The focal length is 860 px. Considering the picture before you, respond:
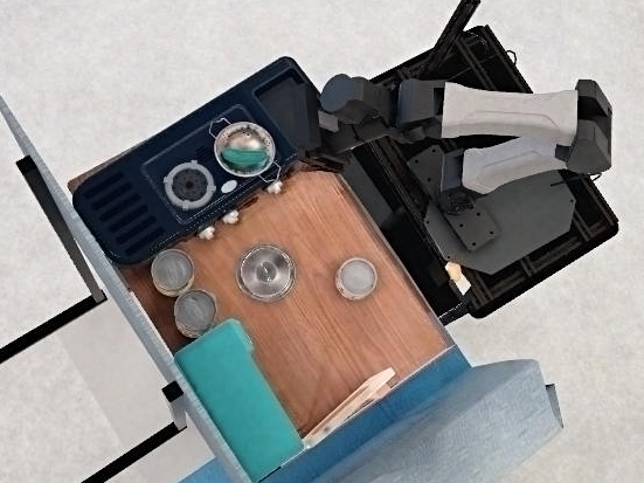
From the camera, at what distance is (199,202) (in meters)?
1.41

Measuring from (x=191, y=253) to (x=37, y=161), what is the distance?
14.53 inches

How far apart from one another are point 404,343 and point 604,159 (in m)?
0.47

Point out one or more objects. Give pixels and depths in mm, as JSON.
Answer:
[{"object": "silver lid", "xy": [261, 277], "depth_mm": 1440}, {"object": "silver colander", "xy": [240, 170], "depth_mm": 1413}]

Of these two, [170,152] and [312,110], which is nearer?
[312,110]

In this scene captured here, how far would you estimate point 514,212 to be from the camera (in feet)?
5.10

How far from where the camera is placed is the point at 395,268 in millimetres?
1484

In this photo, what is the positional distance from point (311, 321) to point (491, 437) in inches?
13.61

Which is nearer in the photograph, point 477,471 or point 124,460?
point 477,471

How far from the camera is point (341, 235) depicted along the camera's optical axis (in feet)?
4.87

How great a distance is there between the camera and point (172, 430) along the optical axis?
6.711 ft

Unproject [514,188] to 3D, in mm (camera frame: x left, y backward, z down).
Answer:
(-355, -1564, -97)

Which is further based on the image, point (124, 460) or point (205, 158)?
point (124, 460)

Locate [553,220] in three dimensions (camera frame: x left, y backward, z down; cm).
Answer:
(-42.5, -155.9, -3.8)

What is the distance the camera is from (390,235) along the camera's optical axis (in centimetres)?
208.4

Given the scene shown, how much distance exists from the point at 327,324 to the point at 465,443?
29.5 centimetres

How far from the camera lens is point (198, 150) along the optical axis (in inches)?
56.60

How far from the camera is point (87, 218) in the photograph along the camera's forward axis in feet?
4.54
